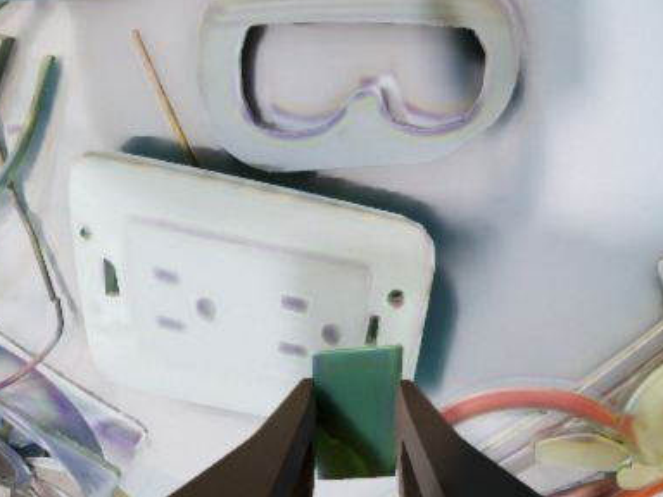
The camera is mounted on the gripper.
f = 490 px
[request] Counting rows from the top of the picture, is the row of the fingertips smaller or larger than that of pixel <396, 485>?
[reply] smaller
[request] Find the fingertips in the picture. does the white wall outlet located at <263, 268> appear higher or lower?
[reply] higher
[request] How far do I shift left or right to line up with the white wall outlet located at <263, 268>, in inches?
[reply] 1.0 in left
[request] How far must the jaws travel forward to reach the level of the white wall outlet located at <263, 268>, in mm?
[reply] 31 mm
